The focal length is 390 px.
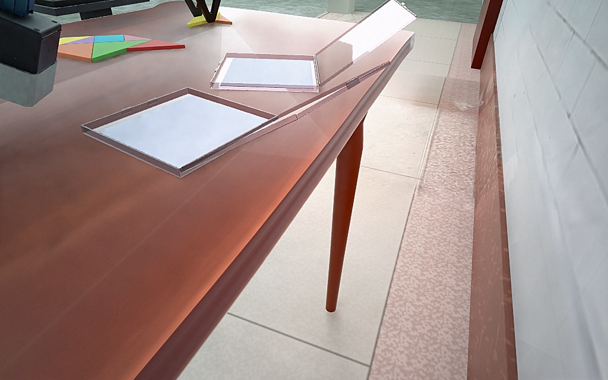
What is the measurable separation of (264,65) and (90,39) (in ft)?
0.848

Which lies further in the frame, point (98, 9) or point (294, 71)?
point (98, 9)

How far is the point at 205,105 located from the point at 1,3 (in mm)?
177

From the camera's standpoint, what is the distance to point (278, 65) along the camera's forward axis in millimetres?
476

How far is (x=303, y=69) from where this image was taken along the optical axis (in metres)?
0.469

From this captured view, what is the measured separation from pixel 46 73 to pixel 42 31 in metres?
0.028

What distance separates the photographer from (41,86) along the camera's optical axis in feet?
0.749

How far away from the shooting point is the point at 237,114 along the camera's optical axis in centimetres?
35.4

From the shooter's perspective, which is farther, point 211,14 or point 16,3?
point 211,14

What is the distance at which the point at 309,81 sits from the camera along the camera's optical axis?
43.2 cm

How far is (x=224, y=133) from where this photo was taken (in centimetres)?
32.1

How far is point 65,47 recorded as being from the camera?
494 mm

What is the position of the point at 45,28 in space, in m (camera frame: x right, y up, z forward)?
(-0.143, 0.090, 0.213)

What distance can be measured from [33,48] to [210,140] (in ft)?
0.423

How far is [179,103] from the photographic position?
36.9 cm

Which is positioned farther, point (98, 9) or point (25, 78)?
point (98, 9)

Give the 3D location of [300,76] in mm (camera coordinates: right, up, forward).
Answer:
(-4, 131, 444)
